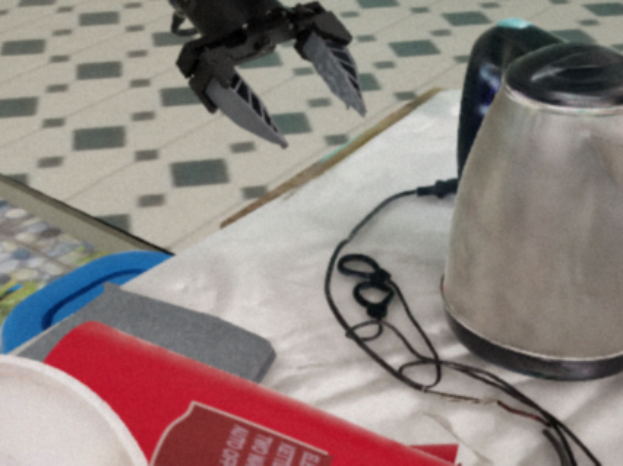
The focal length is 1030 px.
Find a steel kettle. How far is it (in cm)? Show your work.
Position in the image: (521, 263)
Endpoints: (541, 377), (579, 42)
Span in the image = sqrt((579 - 541)^2 + (377 - 42)^2) = 337 px
Actual span: about 24.7 cm
Distance = focal length * actual span / span in the image = 1030 * 24.7 / 337 = 75.5 cm
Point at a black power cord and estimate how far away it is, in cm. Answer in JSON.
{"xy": [451, 192], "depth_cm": 100.9}
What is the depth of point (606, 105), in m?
0.701
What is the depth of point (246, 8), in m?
0.787
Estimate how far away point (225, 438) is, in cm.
51.6
